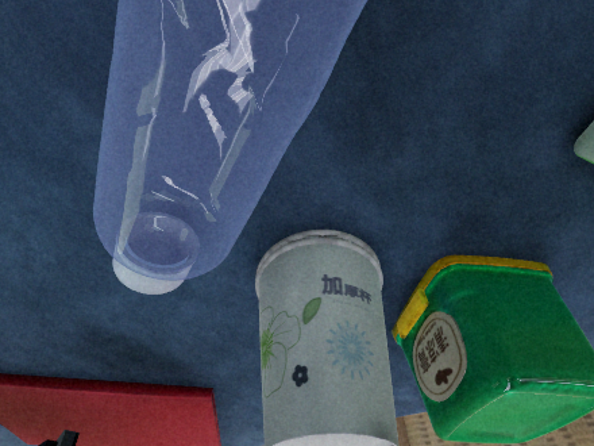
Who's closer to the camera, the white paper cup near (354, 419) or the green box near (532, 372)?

The white paper cup

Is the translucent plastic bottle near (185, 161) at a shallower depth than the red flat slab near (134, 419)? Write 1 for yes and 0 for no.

1

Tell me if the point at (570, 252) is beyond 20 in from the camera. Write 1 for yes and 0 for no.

0

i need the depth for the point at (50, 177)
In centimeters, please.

14.5 cm

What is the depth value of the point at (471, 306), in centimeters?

15.8 cm

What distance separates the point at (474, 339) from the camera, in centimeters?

15.0 cm

